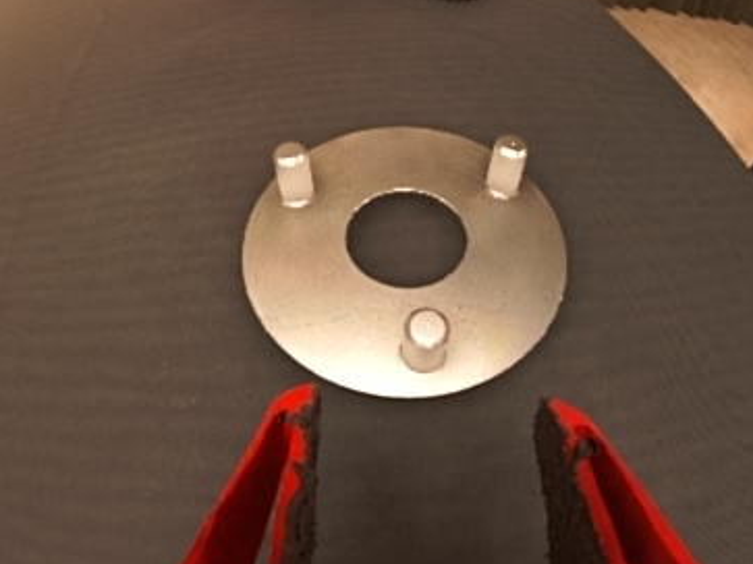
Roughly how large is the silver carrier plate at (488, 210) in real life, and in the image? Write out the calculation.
Physical size ≈ 13.3 cm
Edge pixels: (243, 264), (566, 264)
Size in pixels = 566 − 243 = 323 px
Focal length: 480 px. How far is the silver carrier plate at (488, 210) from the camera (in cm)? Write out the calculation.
Depth = focal length × physical size / size in pixels = 480 × 13.3 / 323 = 19.8 cm
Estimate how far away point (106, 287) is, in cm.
18.8
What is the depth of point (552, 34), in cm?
31.5
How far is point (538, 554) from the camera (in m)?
0.134
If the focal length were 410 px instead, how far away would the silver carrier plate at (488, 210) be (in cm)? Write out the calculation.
Depth = focal length × physical size / size in pixels = 410 × 13.3 / 323 = 16.9 cm
